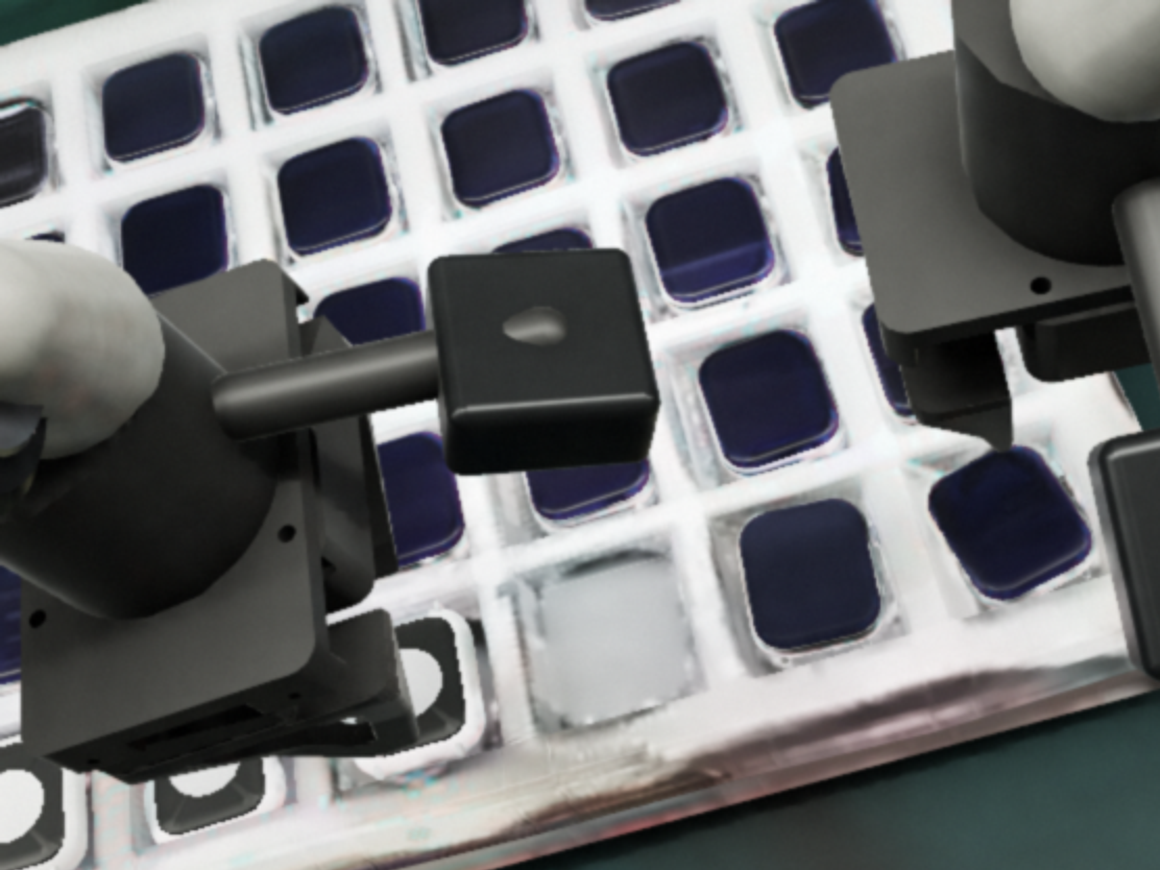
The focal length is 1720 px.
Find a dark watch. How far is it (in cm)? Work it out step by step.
Position in the image: (810, 551)
Edge pixels: (744, 596), (878, 565)
Size in pixels = sqrt((878 - 744)^2 + (596 - 565)^2) = 138 px
Actual size ≈ 3.8 cm
Distance from the camera = focal length * actual size / size in pixels = 1720 * 3.8 / 138 = 47.4 cm
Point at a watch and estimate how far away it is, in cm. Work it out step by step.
Position in the image: (795, 403)
Edge pixels: (707, 422), (830, 383)
Size in pixels = sqrt((830 - 707)^2 + (422 - 383)^2) = 129 px
Actual size ≈ 3.8 cm
Distance from the camera = focal length * actual size / size in pixels = 1720 * 3.8 / 129 = 50.7 cm
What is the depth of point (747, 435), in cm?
50.1
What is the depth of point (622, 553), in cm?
49.5
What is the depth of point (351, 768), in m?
0.47
